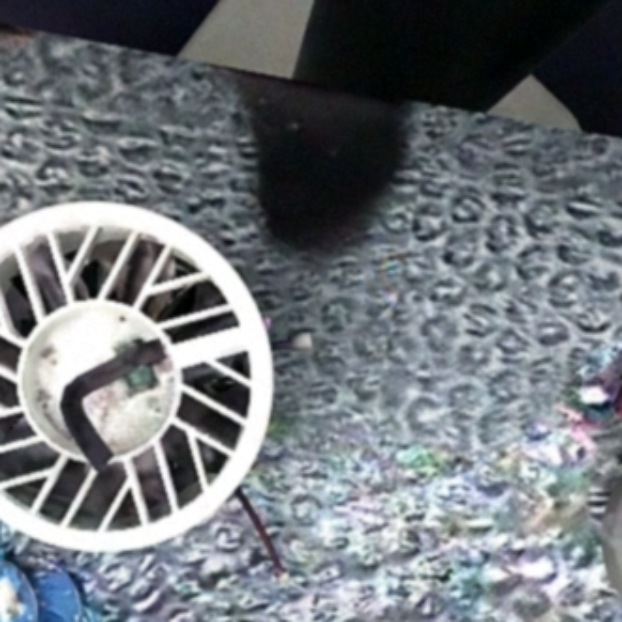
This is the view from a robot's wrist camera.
Of the white fan housing located at (x=74, y=369) and pixel (x=513, y=466), nearest the camera position is the white fan housing located at (x=74, y=369).
Of pixel (x=202, y=6) and pixel (x=143, y=119), nearest the camera position is pixel (x=143, y=119).
Of pixel (x=592, y=162) and pixel (x=46, y=619), nearest the camera position is pixel (x=46, y=619).
